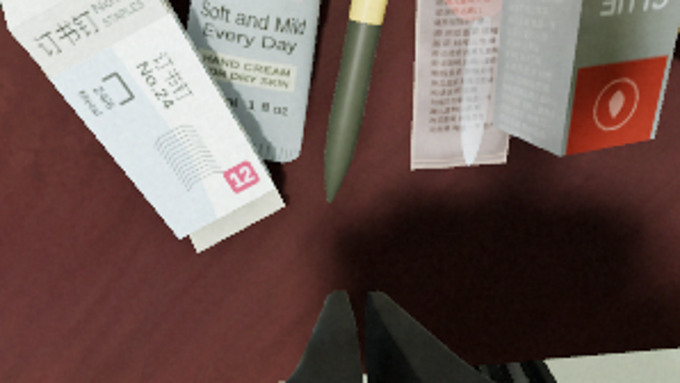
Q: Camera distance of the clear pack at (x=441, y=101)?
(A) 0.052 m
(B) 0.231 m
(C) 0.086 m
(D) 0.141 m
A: D
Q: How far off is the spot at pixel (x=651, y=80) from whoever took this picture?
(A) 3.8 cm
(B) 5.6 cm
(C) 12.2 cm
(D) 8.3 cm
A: C
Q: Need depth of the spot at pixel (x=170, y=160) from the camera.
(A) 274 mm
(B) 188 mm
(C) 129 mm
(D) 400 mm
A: C
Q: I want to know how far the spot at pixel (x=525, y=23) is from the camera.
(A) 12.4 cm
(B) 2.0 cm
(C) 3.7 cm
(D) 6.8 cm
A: A
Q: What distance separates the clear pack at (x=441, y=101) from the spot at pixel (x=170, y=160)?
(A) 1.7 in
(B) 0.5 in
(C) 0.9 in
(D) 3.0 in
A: D
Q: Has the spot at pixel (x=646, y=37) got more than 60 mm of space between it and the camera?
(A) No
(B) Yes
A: B
